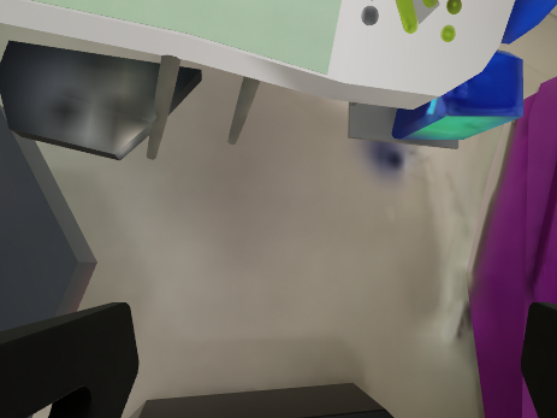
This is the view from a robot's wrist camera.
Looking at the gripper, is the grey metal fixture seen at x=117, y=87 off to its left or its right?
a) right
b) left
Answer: b)
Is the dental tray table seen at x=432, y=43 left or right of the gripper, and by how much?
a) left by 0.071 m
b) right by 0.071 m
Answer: b)
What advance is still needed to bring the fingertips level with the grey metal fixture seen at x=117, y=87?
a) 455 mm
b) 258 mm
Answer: b)
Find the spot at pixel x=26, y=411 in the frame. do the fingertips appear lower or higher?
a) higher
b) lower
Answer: a)
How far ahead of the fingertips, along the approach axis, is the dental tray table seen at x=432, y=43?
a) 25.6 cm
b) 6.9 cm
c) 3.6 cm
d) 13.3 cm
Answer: a)
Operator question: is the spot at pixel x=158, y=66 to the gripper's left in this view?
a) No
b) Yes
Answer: b)
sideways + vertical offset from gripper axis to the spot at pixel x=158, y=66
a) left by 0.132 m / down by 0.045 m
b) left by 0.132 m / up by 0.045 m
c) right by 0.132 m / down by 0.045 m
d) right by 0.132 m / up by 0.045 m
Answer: b)
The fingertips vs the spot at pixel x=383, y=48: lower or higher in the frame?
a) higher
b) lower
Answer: b)
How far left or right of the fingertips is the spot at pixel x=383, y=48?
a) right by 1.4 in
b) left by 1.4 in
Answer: a)
